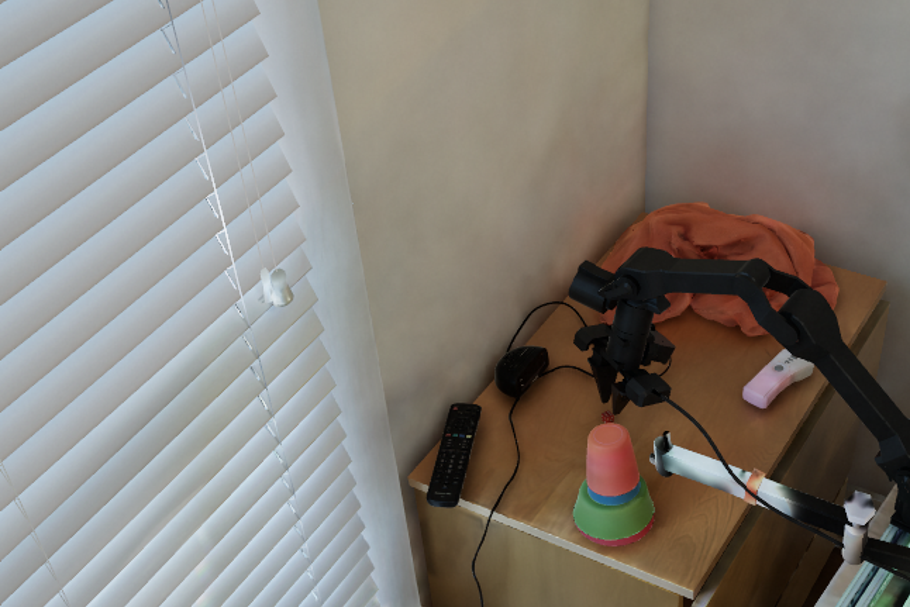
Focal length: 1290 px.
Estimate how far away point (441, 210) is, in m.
1.846
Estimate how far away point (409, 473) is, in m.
2.023
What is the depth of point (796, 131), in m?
2.256
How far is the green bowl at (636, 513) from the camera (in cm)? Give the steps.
Physical size ≈ 11.7 cm
Edges: (573, 511), (653, 505)
Size in the image = √((653 − 573)² + (511 − 505)²) = 80 px
Depth = focal length × physical size / size in the image = 1290 × 11.7 / 80 = 188.7 cm
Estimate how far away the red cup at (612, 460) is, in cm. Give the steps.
Physical size ≈ 10.6 cm
Edges: (612, 422), (612, 497)
Size in the image = 497 − 422 = 75 px
Depth = focal length × physical size / size in the image = 1290 × 10.6 / 75 = 182.3 cm
